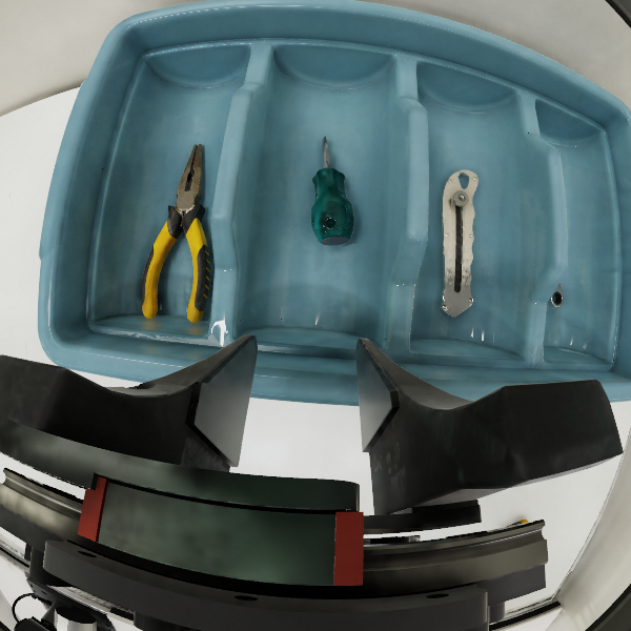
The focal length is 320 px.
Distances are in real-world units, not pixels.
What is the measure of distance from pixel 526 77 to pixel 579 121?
8.6 centimetres

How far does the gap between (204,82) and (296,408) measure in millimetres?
325

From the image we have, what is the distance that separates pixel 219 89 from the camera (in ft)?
0.836

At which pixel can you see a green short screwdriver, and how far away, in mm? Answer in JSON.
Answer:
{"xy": [338, 227], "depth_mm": 230}

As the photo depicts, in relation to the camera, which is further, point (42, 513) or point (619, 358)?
point (619, 358)

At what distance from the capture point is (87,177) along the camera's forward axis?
18.7 cm

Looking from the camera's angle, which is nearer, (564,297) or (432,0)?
(432,0)

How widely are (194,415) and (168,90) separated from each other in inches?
12.54

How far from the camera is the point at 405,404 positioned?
0.254 feet

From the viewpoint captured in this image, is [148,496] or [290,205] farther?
[290,205]

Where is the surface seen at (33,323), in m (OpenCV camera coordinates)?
(-0.318, 0.008, 0.267)

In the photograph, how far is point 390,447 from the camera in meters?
0.090

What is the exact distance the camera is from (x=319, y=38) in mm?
199

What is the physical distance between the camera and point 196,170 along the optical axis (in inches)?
9.85

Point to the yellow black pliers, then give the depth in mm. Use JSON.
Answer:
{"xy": [191, 215], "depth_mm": 244}

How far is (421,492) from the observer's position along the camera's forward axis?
0.061m

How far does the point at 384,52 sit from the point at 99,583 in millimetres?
317

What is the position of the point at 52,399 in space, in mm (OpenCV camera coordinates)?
(-36, 11, 33)

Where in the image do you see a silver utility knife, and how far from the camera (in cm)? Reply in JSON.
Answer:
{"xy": [458, 207], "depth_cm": 25.8}

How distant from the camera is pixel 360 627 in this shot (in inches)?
0.75
